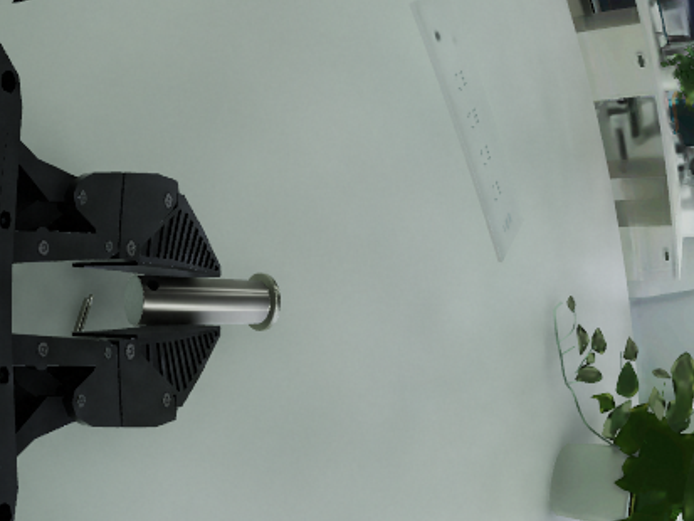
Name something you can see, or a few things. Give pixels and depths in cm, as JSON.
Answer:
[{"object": "potted plant", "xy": [651, 459], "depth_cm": 61.1}]

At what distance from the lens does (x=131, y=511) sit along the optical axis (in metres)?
0.219

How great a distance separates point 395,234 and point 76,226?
298 millimetres

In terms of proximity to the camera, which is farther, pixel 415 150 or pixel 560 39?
pixel 560 39

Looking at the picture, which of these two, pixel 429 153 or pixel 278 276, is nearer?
pixel 278 276

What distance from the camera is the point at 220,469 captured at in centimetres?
26.3

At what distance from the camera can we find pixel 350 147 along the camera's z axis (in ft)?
1.185

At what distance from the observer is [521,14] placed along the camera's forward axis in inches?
26.00

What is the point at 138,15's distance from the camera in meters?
0.234

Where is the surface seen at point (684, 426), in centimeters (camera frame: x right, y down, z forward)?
(49.1, 23.8, 62.5)

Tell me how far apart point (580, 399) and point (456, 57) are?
624mm

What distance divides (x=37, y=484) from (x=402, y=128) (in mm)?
352

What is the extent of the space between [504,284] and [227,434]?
15.07 inches

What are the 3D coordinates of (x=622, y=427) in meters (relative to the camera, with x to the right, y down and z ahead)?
(0.392, 0.236, 0.647)

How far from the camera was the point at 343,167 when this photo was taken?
35.5 centimetres

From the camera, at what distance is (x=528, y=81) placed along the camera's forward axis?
0.657 m

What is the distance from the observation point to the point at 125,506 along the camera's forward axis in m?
0.217

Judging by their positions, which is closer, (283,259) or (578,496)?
(283,259)
